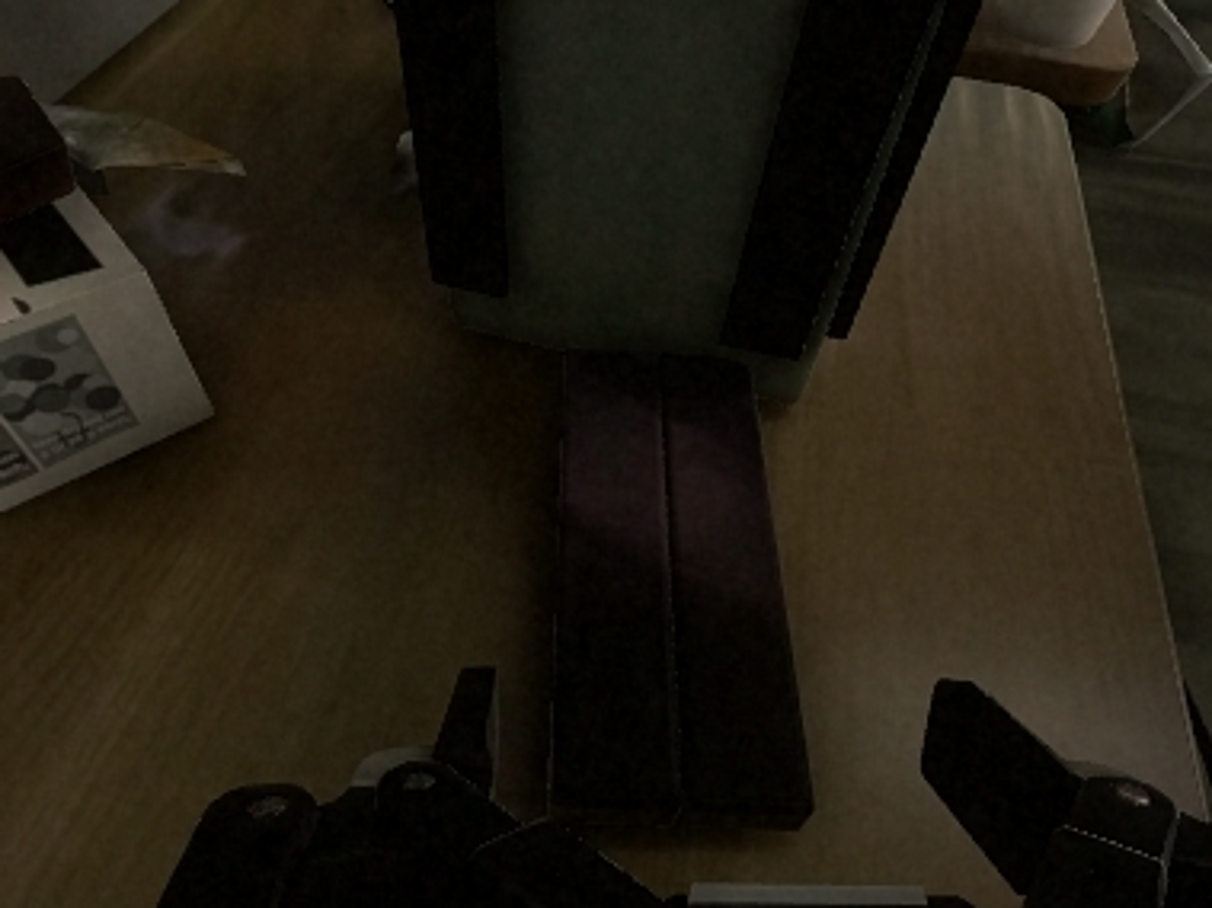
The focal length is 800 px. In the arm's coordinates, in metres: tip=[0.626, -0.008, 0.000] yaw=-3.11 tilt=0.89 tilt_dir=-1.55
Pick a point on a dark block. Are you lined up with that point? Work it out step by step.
Dark block: pixel (673, 660)
Going straight down, the gripper lands at: (680, 744)
Error right in the picture ≈ 0.000 m
Error up in the picture ≈ 0.023 m
Picture right, in the arm's axes = (cos(yaw), sin(yaw)) = (cos(-3.11), sin(-3.11)) = (-1.000, -0.032)
Picture up, in the arm's axes = (-sin(yaw), cos(yaw)) = (0.032, -1.000)
Move = error right * picture right + error up * picture up = 0.000 * (-1.000, -0.032) + 0.023 * (0.032, -1.000) = (0.001, -0.023) m
Goal = tip + move = (0.626, -0.008) + (0.001, -0.023) = (0.627, -0.031) m
Length of the move = sqrt(0.001^2 + (-0.023)^2) = 0.023 m
Lined up (within 0.02 m)? 0.023 >= 0.02, so no
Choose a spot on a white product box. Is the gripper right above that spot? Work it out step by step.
White product box: pixel (55, 330)
Going straight down, the gripper lands at: (680, 744)
Error right in the picture ≈ -0.170 m
Error up in the picture ≈ 0.100 m
Picture right, in the arm's axes = (cos(yaw), sin(yaw)) = (cos(-3.11), sin(-3.11)) = (-1.000, -0.032)
Picture up, in the arm's axes = (-sin(yaw), cos(yaw)) = (0.032, -1.000)
Move = error right * picture right + error up * picture up = -0.170 * (-1.000, -0.032) + 0.100 * (0.032, -1.000) = (0.173, -0.095) m
Goal = tip + move = (0.626, -0.008) + (0.173, -0.095) = (0.799, -0.103) m
Length of the move = sqrt(0.173^2 + (-0.095)^2) = 0.197 m
Lined up (within 0.02 m)? 0.197 >= 0.02, so no
